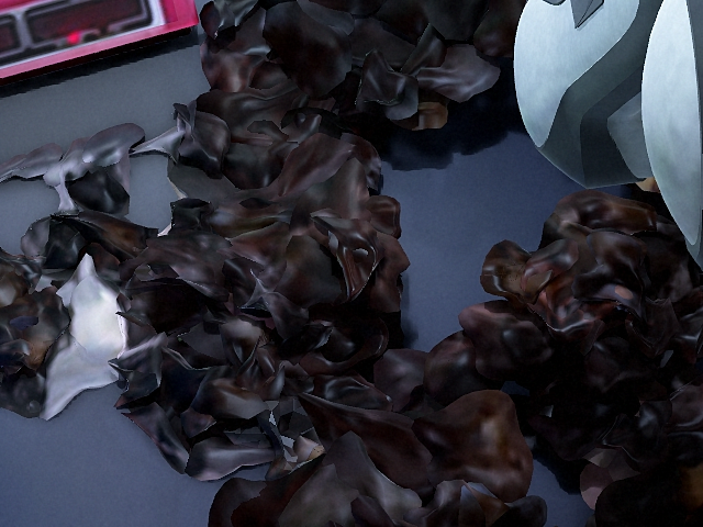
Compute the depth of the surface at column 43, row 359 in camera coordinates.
4.4 ft.
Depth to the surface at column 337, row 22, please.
4.8 ft.
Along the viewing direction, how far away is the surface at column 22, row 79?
4.9 ft.
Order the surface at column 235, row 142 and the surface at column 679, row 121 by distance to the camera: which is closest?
The surface at column 679, row 121.
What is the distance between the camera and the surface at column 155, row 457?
4.3 ft.
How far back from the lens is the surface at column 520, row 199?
4.6 ft.
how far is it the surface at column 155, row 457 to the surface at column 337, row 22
1.1 ft.
